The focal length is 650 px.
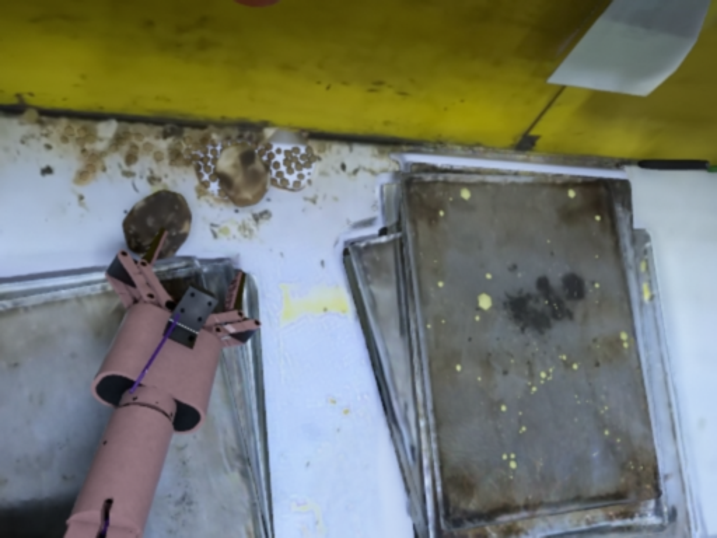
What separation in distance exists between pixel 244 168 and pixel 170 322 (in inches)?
13.38

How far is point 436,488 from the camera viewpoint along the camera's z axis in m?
0.743

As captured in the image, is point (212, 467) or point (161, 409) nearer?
point (161, 409)

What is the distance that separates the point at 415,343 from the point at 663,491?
1.268 ft

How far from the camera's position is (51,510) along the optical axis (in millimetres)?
648

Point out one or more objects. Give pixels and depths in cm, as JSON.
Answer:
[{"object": "mottled tan disc", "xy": [238, 167], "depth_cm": 82.5}, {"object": "trays", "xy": [364, 324], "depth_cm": 79.8}, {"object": "black knife handle", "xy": [705, 163], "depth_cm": 90.7}, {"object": "tray", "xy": [527, 338], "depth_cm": 82.2}]

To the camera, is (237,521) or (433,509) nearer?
(237,521)

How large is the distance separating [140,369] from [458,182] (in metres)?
0.496

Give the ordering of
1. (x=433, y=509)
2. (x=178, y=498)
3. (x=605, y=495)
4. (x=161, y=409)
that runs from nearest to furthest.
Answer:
(x=161, y=409), (x=178, y=498), (x=433, y=509), (x=605, y=495)

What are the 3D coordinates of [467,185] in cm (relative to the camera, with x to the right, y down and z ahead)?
(14.2, -10.9, 84.6)

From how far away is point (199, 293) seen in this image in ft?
1.756

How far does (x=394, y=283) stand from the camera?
0.818 metres

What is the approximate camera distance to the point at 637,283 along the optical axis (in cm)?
89.9

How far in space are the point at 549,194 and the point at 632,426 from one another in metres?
0.323

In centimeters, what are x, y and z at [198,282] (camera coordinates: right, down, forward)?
(-18.0, 1.5, 72.7)

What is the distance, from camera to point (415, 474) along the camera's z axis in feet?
2.525

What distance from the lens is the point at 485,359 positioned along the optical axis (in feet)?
2.622

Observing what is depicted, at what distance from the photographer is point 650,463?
0.832 meters
